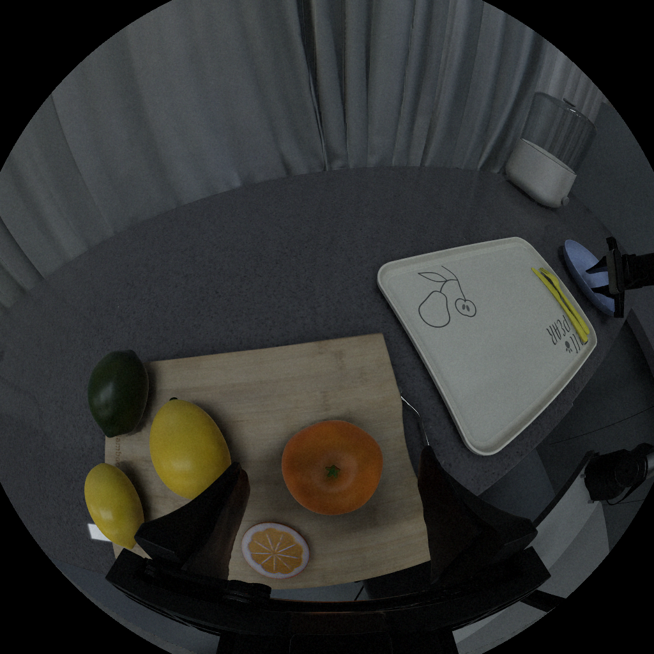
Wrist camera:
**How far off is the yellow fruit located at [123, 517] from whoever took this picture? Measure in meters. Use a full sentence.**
In camera coordinates, the yellow fruit located at [123, 517] has a depth of 0.111 m.

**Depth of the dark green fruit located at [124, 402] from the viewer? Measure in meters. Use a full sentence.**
From the look of it, the dark green fruit located at [124, 402] is 0.161 m from the camera.

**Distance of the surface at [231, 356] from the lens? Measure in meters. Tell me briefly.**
The depth of the surface at [231, 356] is 0.236 m.

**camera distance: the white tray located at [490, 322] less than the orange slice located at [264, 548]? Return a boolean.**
false

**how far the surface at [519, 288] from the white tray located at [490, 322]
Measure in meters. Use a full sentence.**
Measured in 3D, the distance from the surface at [519, 288] to the white tray located at [490, 322] is 0.114 m.

